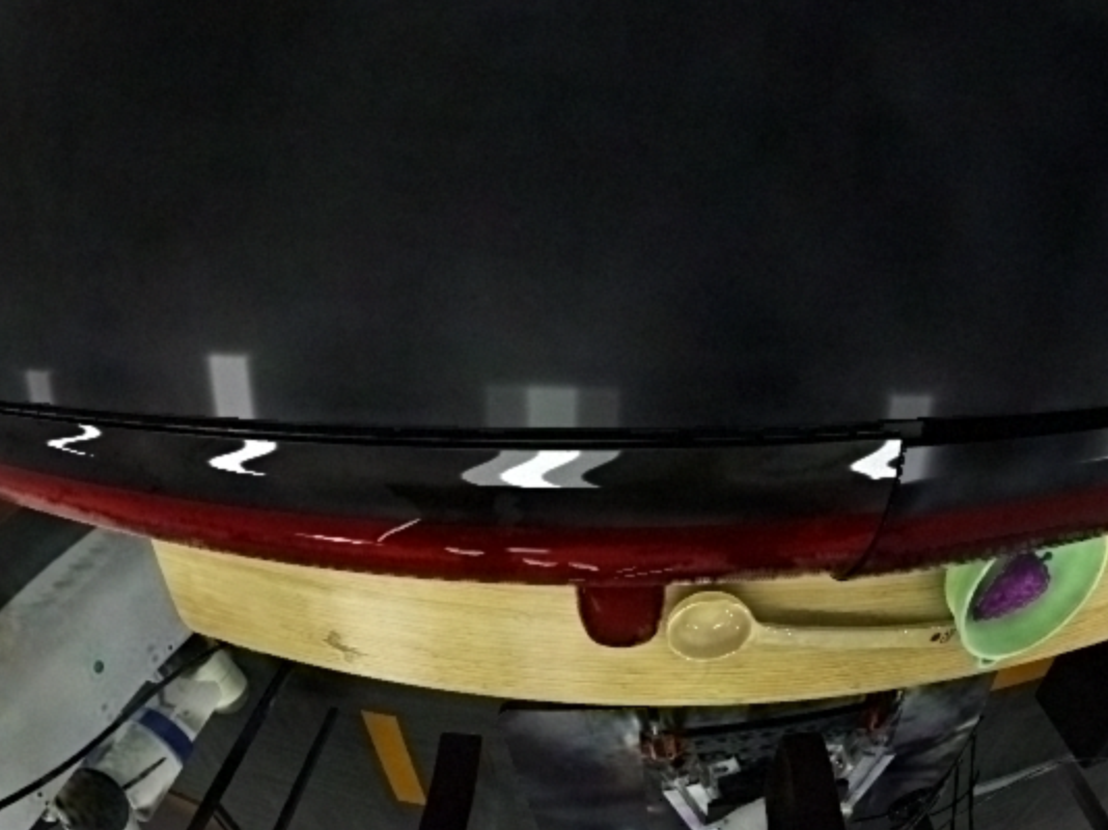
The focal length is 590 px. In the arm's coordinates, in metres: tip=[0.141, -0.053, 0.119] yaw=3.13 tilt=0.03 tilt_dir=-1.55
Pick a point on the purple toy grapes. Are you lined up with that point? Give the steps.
Purple toy grapes: at (1019, 582)
Where the gripper would land: (629, 577)
Offset right in the picture ≈ 0.321 m
Offset up in the picture ≈ -0.196 m
Picture right, in the arm's axes = (cos(yaw), sin(yaw)) = (cos(3.13), sin(3.13)) = (-1.000, 0.012)
Picture up, in the arm's axes = (-sin(yaw), cos(yaw)) = (-0.012, -1.000)
Move = offset right * picture right + offset up * picture up = 0.321 * (-1.000, 0.012) + (-0.196) * (-0.012, -1.000) = (-0.319, 0.200) m
New position = tip + move = (0.141, -0.053) + (-0.319, 0.200) = (-0.178, 0.147) m
Length of the move = sqrt((-0.319)^2 + 0.200^2) = 0.377 m
Lined up (within 0.02 m)? 0.377 >= 0.02, so no
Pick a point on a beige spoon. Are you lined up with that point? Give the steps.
Beige spoon: at (710, 615)
Where the gripper would land: (629, 577)
Offset right in the picture ≈ 0.067 m
Offset up in the picture ≈ -0.221 m
Picture right, in the arm's axes = (cos(yaw), sin(yaw)) = (cos(3.13), sin(3.13)) = (-1.000, 0.012)
Picture up, in the arm's axes = (-sin(yaw), cos(yaw)) = (-0.012, -1.000)
Move = offset right * picture right + offset up * picture up = 0.067 * (-1.000, 0.012) + (-0.221) * (-0.012, -1.000) = (-0.064, 0.222) m
New position = tip + move = (0.141, -0.053) + (-0.064, 0.222) = (0.077, 0.169) m
Length of the move = sqrt((-0.064)^2 + 0.222^2) = 0.231 m
Lined up (within 0.02 m)? 0.231 >= 0.02, so no
